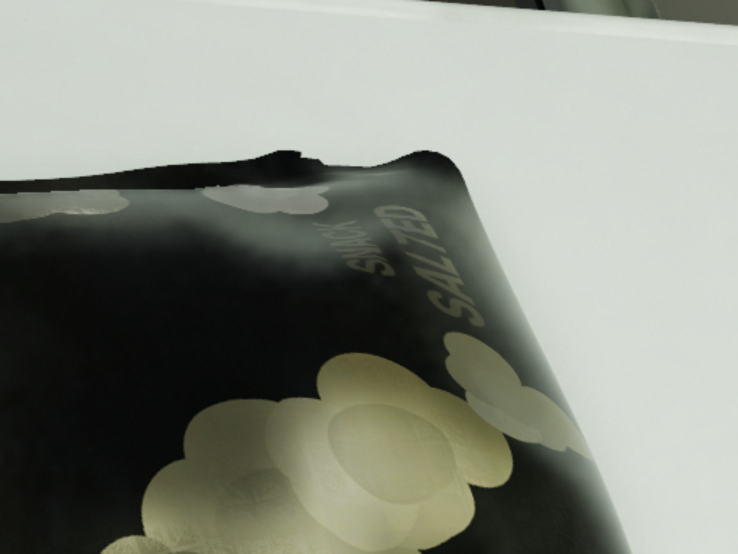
The range from the camera to point [354, 15] is 583 mm.
The distance between the lens and point [702, 207] is 554 mm.
The estimated distance from point [337, 398] to point [426, 278] is 41 mm.
The camera is separated from point [426, 278] by 512 mm.
Measured in 3D, the distance from point [702, 207] to point [68, 31] is 100 mm.
The direct distance between point [442, 33] and point [719, 97] works out to 43 mm.
The camera sees point [68, 31] at a depth of 577 mm.
From the camera's viewpoint, the farther of point [337, 398] and point [442, 33] is point [442, 33].
